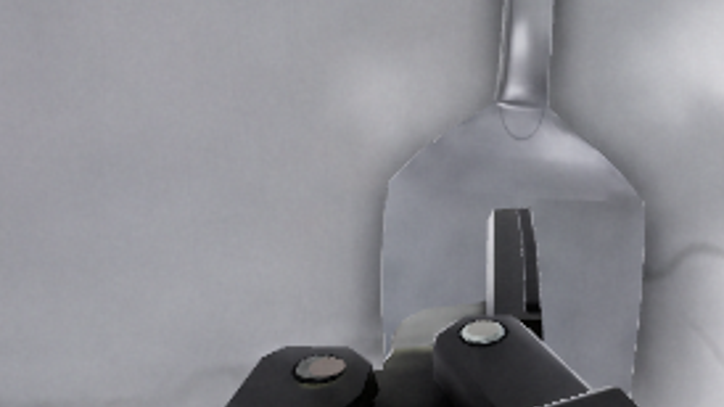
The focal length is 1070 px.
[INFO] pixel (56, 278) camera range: 0.271 meters
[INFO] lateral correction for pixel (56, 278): left
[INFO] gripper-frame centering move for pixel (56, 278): 0.143 meters left and 0.050 meters down
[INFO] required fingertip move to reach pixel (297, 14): 0.082 meters left, 0.008 meters up and 0.125 meters forward
